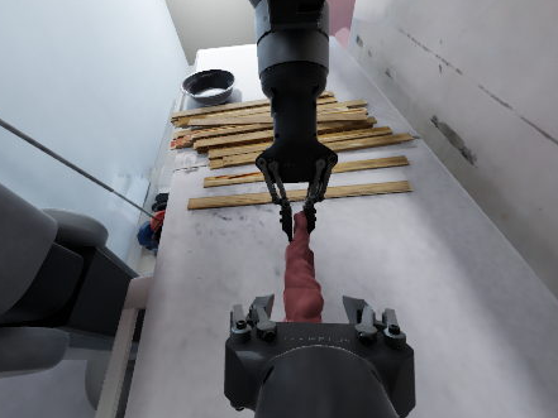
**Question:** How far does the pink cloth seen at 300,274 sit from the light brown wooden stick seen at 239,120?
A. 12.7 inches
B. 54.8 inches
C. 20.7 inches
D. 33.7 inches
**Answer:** C.

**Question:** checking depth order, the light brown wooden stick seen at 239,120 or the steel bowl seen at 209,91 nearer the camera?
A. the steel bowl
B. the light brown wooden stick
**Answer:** B.

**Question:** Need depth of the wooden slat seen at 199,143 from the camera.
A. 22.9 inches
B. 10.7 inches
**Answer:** A.

